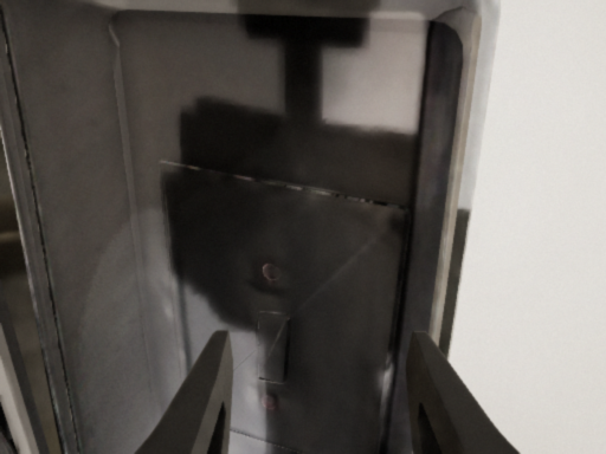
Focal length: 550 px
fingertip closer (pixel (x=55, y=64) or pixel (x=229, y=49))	Pixel (x=229, y=49)
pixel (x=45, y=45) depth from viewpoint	21.5cm
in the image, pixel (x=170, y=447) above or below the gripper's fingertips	Below
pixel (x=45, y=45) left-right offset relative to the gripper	10.5cm left
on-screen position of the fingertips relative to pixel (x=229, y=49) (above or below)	Below
